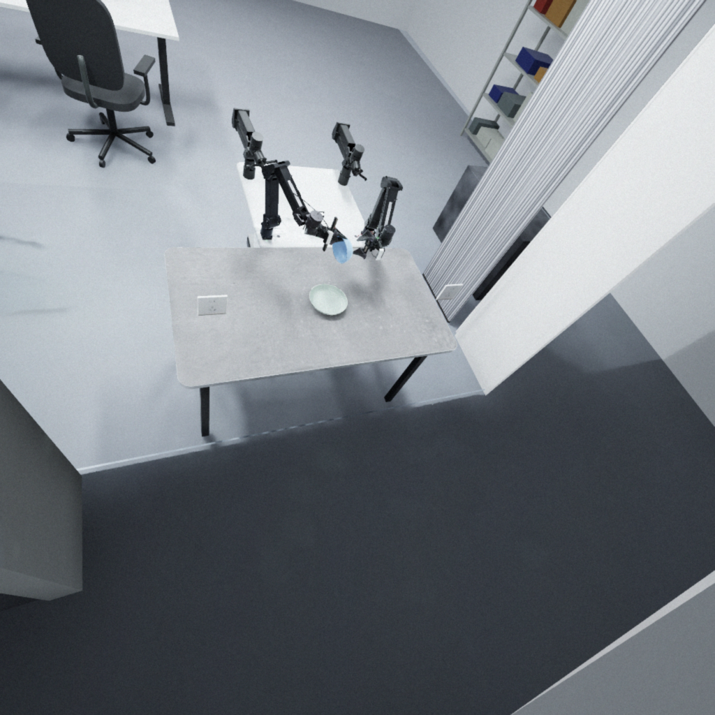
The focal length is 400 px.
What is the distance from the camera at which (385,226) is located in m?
2.00

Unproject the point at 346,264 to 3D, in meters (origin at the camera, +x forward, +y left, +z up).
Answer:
(2.213, 0.060, 0.521)

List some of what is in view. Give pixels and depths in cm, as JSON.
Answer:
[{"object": "green plate", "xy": [329, 296], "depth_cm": 203.6}]

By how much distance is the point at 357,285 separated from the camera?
2.15 meters

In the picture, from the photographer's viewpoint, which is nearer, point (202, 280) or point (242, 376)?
point (242, 376)

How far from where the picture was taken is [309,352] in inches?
71.46

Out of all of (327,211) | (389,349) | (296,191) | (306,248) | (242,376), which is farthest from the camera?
(327,211)

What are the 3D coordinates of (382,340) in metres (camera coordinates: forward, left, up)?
(1.989, -0.124, 0.086)

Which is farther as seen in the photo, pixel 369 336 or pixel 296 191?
pixel 369 336

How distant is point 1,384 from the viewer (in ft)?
3.85

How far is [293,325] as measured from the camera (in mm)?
1871

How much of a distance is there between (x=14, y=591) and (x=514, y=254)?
11.120 feet

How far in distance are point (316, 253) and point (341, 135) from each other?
889mm

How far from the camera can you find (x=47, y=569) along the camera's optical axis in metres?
1.35

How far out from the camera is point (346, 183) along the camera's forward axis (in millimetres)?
2585

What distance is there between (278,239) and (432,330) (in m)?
0.97

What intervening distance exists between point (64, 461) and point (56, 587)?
1.587ft

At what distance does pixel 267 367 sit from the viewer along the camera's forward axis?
170.7 cm
